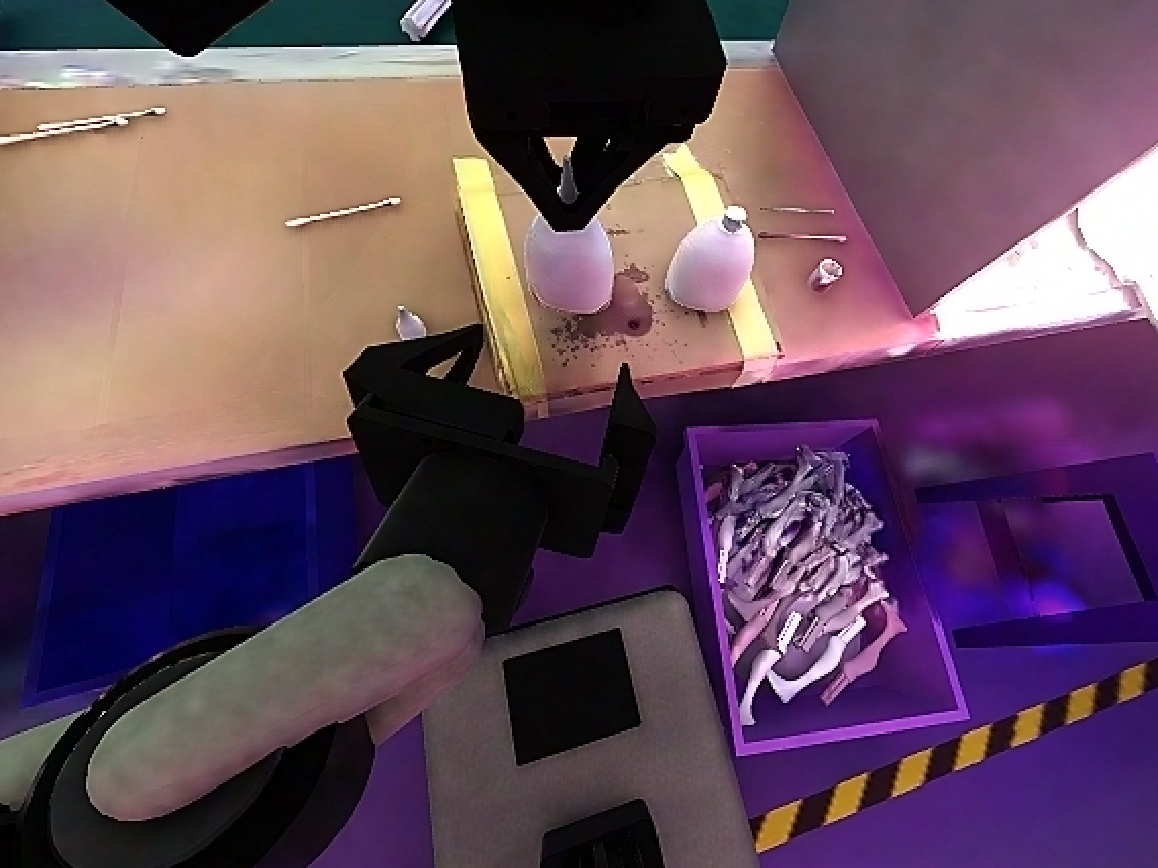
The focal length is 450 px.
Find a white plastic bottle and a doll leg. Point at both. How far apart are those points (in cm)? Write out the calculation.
White plastic bottle: pixel (567, 276), depth ≈ 23.3 cm
Doll leg: pixel (423, 21), depth ≈ 37.4 cm
Offset in the image plane ≈ 29.5 cm
Depth offset = 37.4 - 23.3 = 14.1 cm
Distance = √(offset in the image plane² + depth offset²) = √(29.5² + 14.1²) = 32.7 cm
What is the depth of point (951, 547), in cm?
111.8
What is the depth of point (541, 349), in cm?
27.7
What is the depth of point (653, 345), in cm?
28.8
